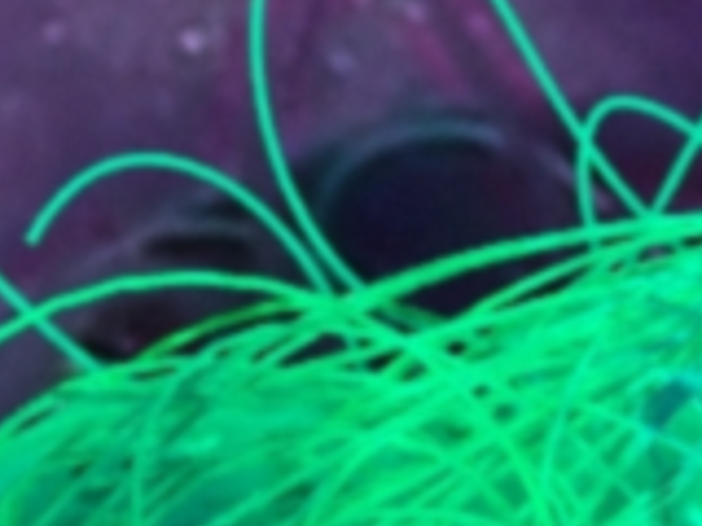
Camera distance of point (559,440)? About 0.545 metres.
What's the z-distance of point (669,111) from the camera? About 0.583 metres.
Guess how far point (15,453) is from the lens. About 0.555 metres.
If I'm looking through this camera, how far away is point (326,453)? About 0.549 metres.
